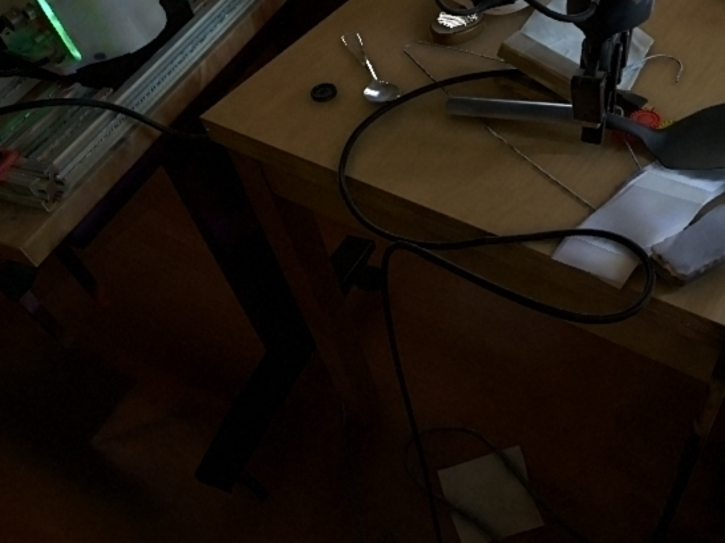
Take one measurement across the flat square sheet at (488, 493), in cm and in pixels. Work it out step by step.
True size ≈ 15.9 cm
Opposite edges: (477, 458), (502, 537)
Size in the image = √((502 - 477)² + (537 - 458)²) = 83 px
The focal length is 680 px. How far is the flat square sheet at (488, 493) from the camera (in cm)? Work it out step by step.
Depth = focal length · true size / size in the image = 680 · 15.9 / 83 = 130.3 cm
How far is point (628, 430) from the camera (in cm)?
132.4
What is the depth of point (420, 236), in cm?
75.5
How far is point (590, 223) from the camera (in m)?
0.63
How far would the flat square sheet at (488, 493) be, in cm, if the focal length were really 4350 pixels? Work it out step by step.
Depth = focal length · true size / size in the image = 4350 · 15.9 / 83 = 833.3 cm
